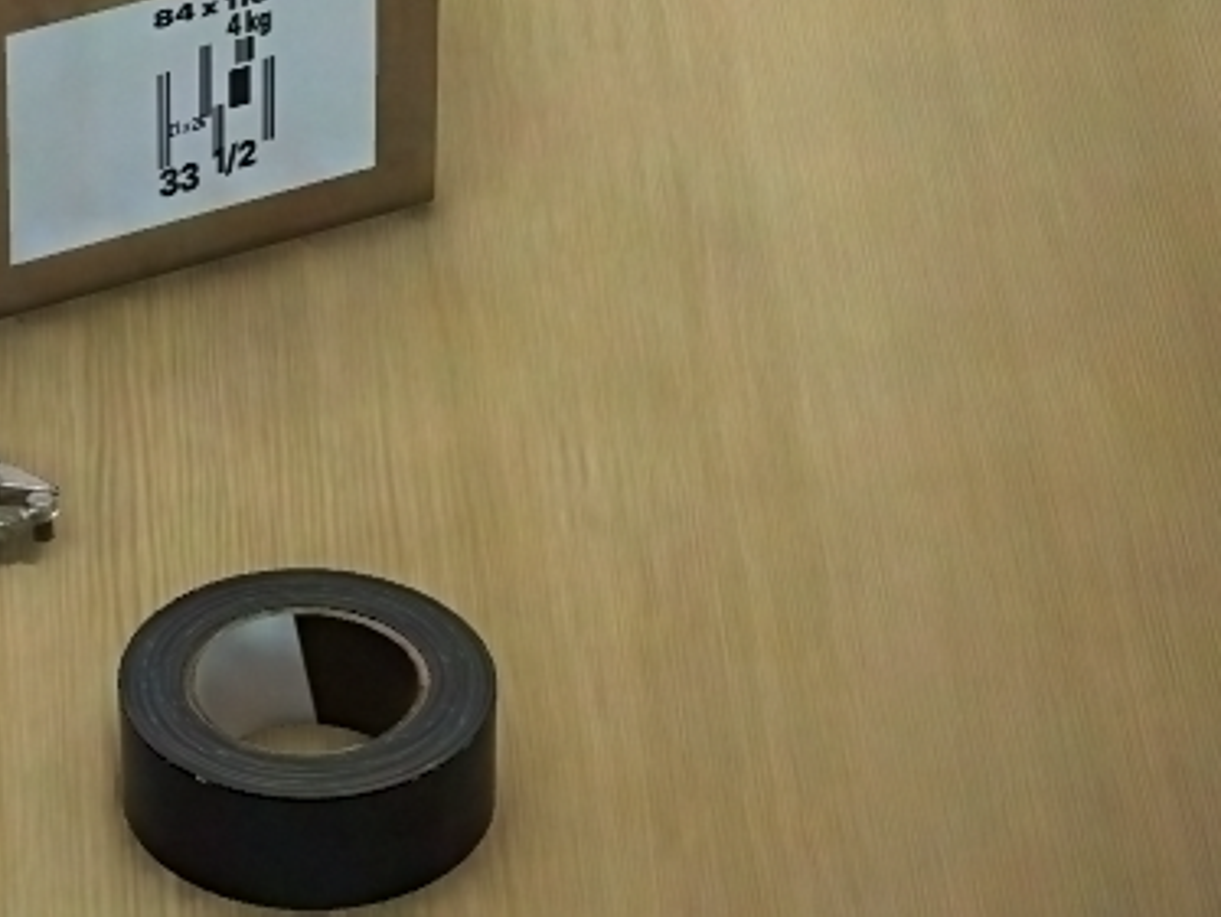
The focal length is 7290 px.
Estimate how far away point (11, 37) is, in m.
2.64
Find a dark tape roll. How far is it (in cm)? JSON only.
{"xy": [380, 807], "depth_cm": 239.8}
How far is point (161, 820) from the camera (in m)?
2.43
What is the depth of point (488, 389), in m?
2.67
